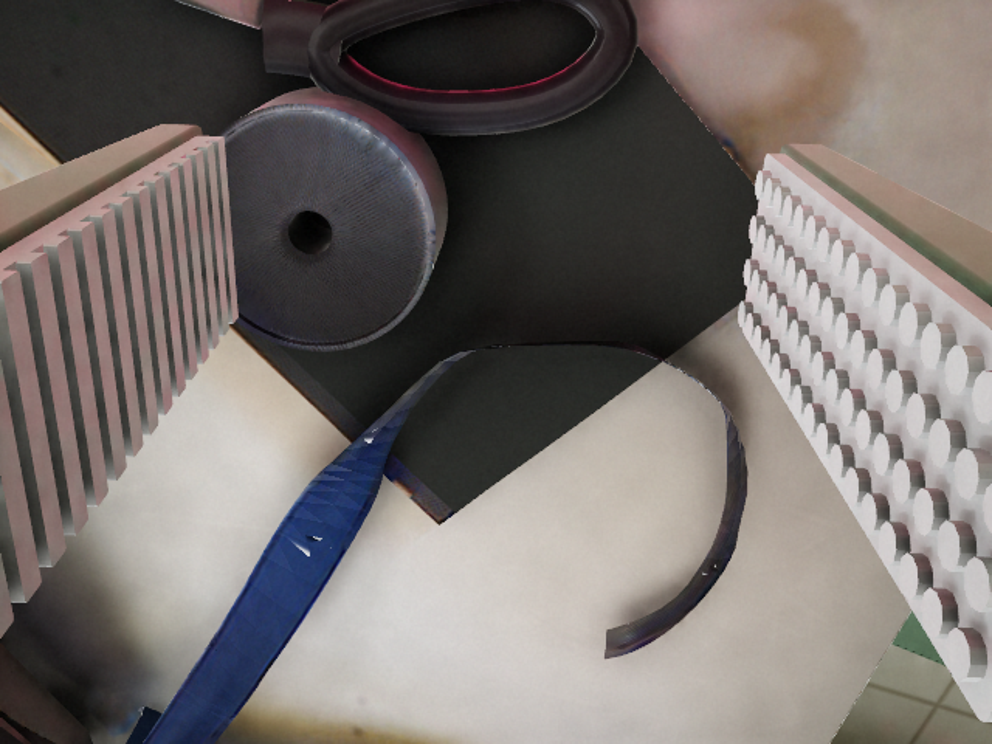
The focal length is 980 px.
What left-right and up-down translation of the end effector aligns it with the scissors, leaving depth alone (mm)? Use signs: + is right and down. -39, -17
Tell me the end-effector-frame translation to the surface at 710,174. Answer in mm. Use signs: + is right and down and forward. 45, 13, 94
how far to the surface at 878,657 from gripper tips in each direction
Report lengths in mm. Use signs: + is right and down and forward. 101, 142, 95
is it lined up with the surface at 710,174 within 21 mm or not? no
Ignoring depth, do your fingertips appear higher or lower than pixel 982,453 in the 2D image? higher
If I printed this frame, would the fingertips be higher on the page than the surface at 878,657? yes
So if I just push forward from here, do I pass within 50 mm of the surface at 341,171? yes
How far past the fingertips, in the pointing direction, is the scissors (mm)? 89
